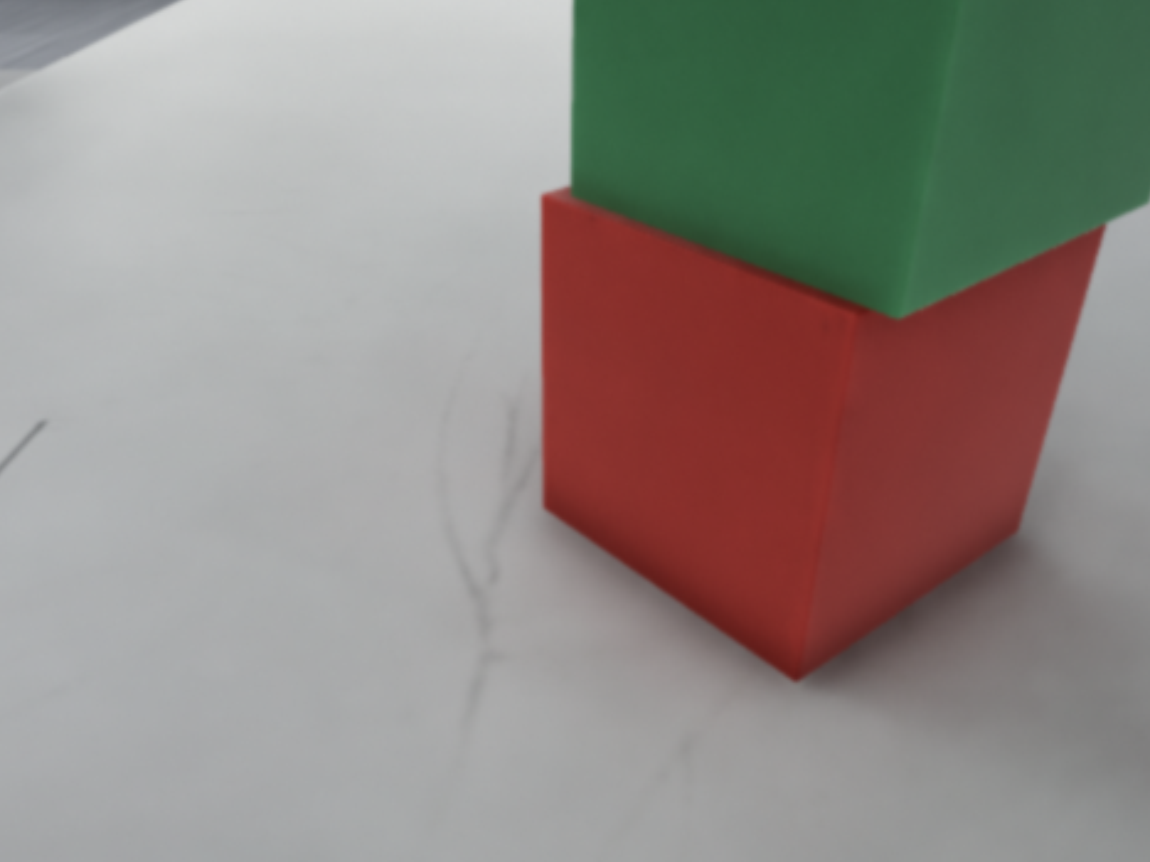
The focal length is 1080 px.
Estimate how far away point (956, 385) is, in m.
0.126
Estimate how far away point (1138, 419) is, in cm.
18.3
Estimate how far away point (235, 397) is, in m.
0.201
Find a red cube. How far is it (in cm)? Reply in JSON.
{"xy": [683, 380], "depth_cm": 13.1}
